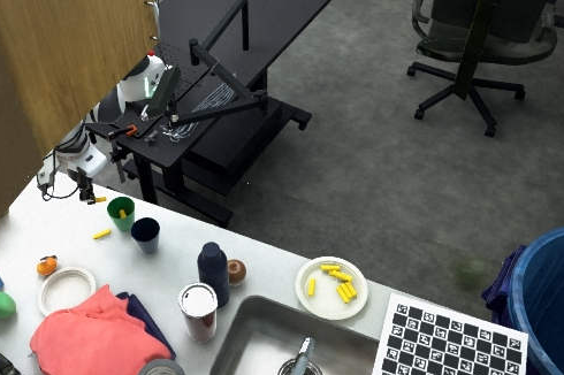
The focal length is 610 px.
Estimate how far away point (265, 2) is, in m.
2.565
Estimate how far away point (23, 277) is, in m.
1.661
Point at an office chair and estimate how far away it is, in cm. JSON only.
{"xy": [497, 24], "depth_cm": 258.5}
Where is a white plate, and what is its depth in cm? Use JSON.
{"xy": [326, 292], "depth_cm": 156.1}
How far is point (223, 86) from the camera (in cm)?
219.8
